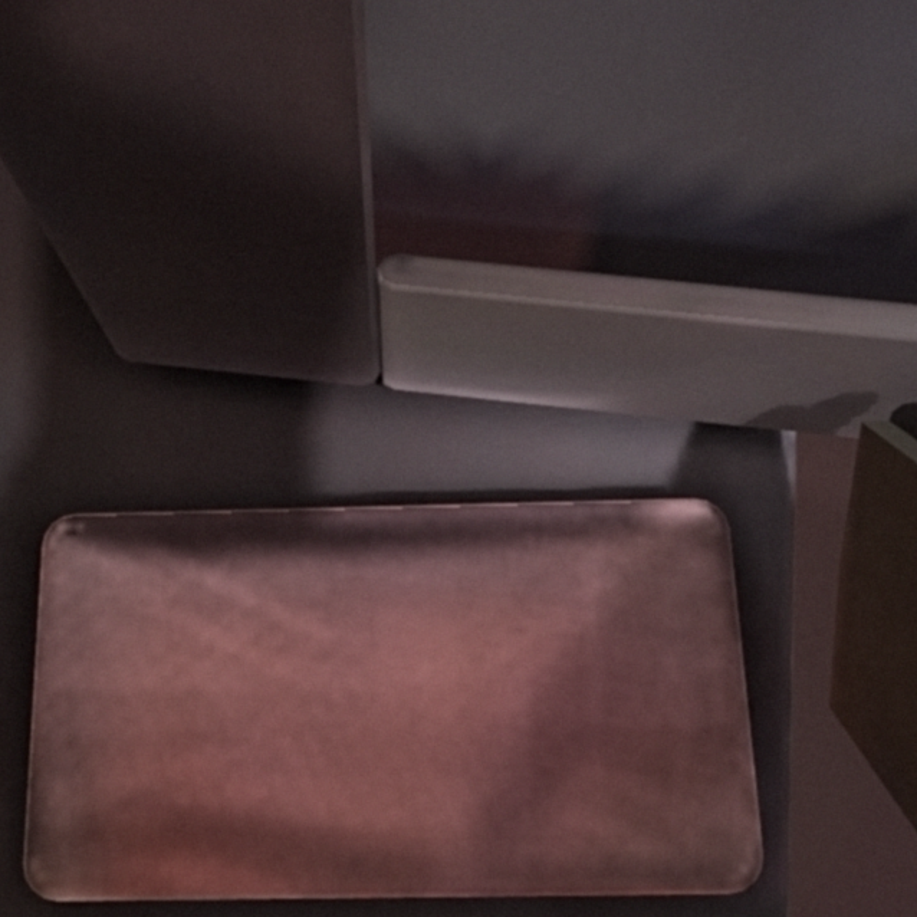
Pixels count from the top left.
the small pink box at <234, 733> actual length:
61 millimeters
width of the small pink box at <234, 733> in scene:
33 millimeters
